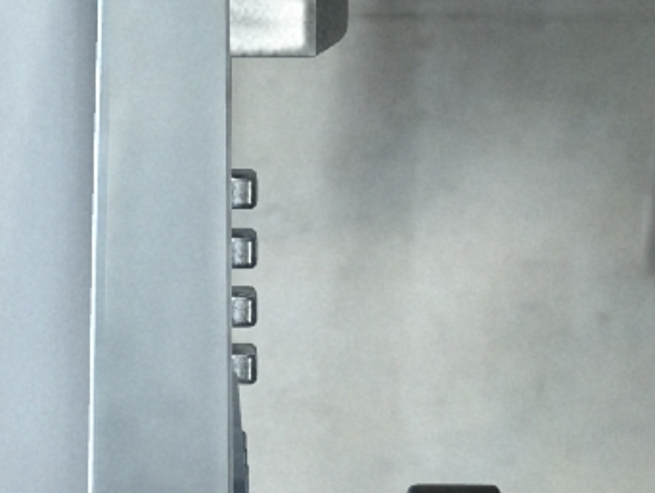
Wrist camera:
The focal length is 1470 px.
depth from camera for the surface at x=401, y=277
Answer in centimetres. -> 99.0 cm.
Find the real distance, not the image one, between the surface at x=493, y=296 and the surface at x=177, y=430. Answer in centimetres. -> 91.2 cm.
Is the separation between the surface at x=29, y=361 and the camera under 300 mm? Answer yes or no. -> Yes.
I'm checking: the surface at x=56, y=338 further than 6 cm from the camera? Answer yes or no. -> Yes.
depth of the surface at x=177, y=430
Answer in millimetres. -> 94 mm.
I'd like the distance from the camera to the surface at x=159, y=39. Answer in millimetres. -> 102 mm.
